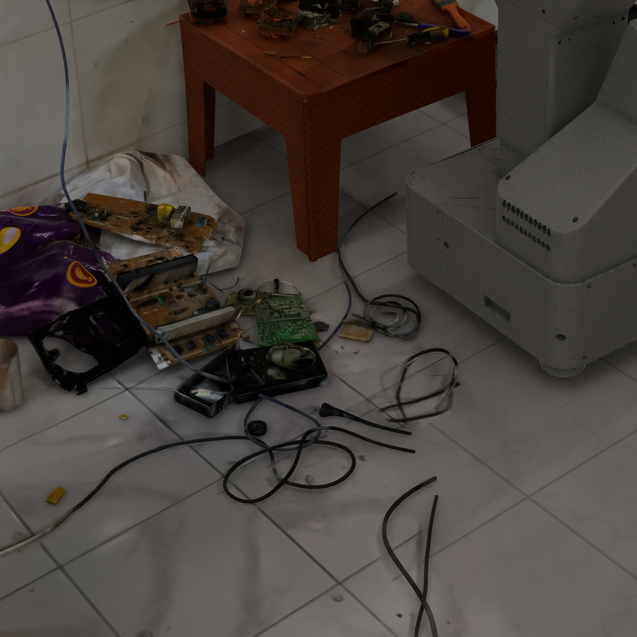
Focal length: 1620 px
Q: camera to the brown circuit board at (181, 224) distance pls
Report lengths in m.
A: 3.32 meters
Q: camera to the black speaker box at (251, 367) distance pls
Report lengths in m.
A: 3.03 meters
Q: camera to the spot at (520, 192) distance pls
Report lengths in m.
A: 2.87 meters
